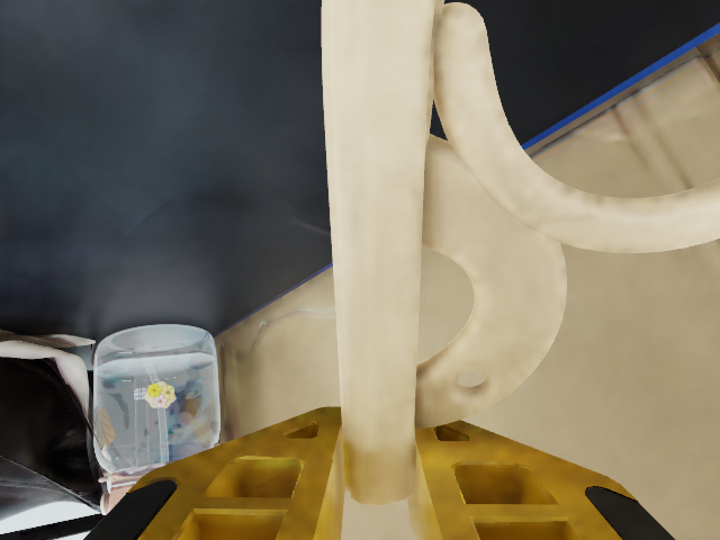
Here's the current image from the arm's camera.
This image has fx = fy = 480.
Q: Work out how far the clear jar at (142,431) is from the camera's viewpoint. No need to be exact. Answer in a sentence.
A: Its depth is about 43 cm.
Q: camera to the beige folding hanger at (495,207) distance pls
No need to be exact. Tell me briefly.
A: Approximately 6 cm.
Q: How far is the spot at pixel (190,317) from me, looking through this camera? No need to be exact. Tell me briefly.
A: Approximately 48 cm.
